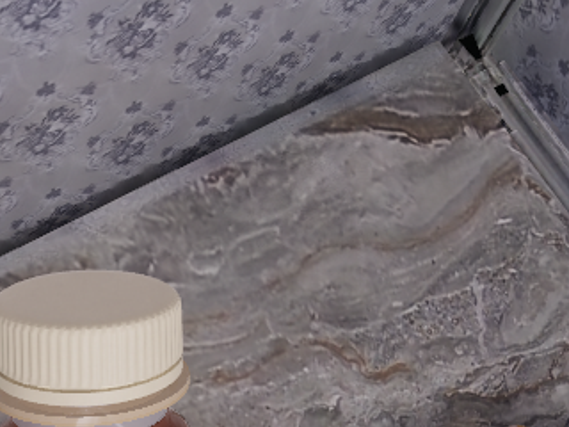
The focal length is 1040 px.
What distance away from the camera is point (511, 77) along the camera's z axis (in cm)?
86.2

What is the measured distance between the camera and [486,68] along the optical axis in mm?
872

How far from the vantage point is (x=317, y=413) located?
67.0cm

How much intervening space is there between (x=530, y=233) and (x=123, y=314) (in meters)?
0.59

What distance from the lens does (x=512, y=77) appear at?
861 millimetres

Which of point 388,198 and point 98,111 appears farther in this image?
point 388,198

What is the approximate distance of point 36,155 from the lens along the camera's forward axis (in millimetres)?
629

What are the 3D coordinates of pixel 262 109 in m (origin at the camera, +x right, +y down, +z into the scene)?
(-0.016, -0.077, 0.773)

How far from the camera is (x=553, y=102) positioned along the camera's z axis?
32.98 inches

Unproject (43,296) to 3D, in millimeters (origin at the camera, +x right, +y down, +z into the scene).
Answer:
(-50, 17, 214)

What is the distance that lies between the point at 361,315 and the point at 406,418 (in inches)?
2.96

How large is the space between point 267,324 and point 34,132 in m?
0.20

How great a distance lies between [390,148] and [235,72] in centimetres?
13.8

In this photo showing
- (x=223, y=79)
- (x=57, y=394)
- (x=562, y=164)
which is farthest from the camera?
(x=562, y=164)

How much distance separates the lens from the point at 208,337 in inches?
26.72

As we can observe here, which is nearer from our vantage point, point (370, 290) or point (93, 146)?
point (93, 146)

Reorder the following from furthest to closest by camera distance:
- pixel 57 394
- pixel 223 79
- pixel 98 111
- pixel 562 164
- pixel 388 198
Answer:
pixel 562 164, pixel 388 198, pixel 223 79, pixel 98 111, pixel 57 394

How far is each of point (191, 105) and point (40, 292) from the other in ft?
1.60

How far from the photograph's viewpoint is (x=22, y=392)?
0.20 metres

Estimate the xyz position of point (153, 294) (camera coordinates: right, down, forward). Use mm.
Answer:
(-27, 17, 217)

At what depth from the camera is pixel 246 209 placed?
0.72 metres

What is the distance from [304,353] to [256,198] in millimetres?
115
